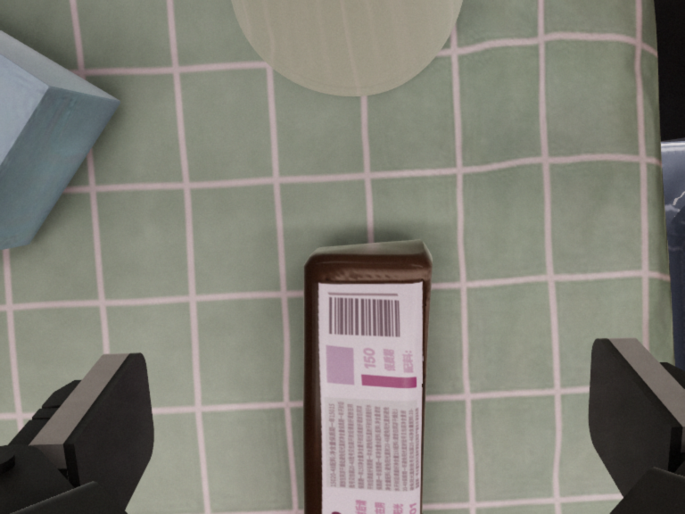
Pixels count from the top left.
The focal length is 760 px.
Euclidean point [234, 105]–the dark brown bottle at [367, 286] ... 10.2 cm
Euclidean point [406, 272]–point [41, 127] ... 14.1 cm
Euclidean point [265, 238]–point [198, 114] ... 6.0 cm
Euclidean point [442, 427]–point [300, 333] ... 7.6 cm
